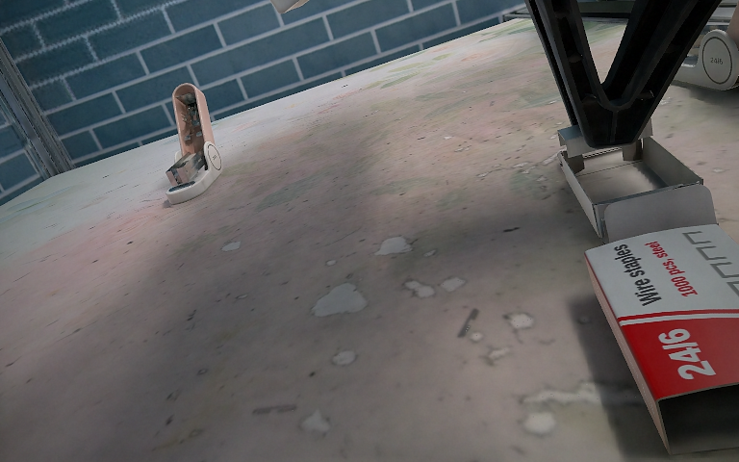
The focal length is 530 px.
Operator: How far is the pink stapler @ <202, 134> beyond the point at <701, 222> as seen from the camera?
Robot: 0.289 metres.
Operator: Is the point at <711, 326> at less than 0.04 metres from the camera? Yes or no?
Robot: No.
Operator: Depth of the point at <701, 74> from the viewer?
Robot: 0.244 metres.
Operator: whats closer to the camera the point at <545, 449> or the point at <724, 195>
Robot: The point at <545, 449>.
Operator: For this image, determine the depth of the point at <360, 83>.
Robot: 0.632 metres.
